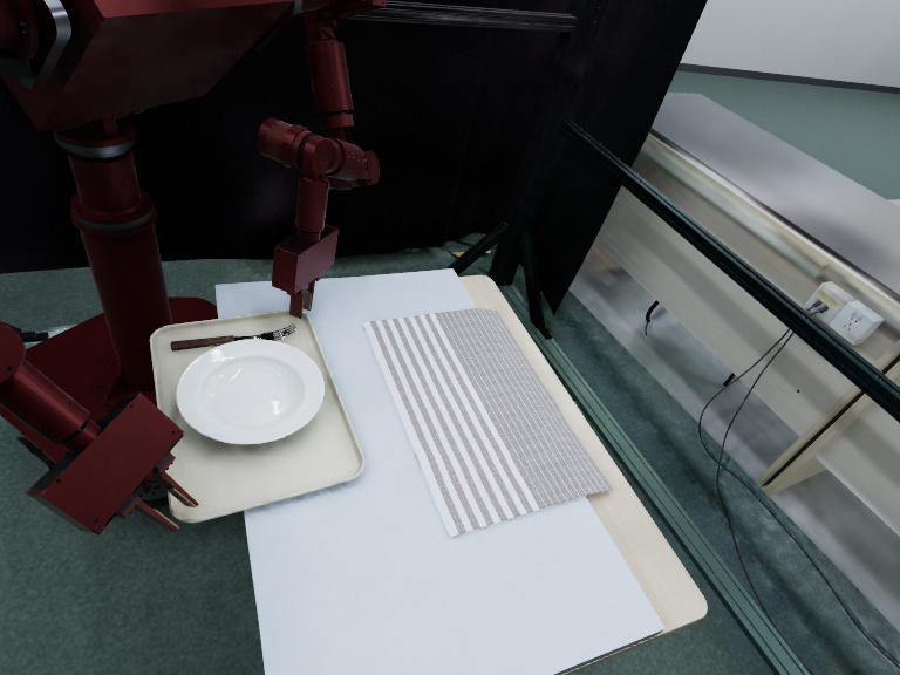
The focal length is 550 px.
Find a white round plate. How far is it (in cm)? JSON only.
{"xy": [240, 401], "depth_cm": 85.3}
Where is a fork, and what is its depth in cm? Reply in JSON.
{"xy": [191, 345], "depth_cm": 91.8}
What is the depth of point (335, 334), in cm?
102.6
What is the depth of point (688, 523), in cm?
164.3
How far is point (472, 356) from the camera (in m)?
1.049
